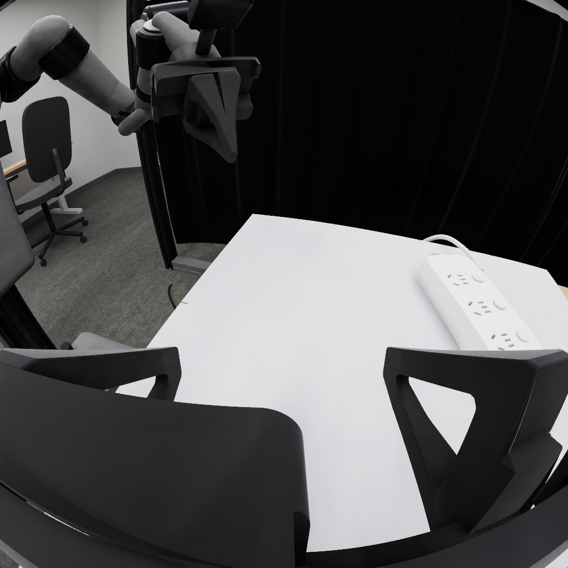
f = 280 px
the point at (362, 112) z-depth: 853 mm
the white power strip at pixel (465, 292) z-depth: 227 mm
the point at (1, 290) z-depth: 292 mm
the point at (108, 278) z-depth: 1354 mm
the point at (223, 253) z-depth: 330 mm
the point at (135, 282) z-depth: 1323 mm
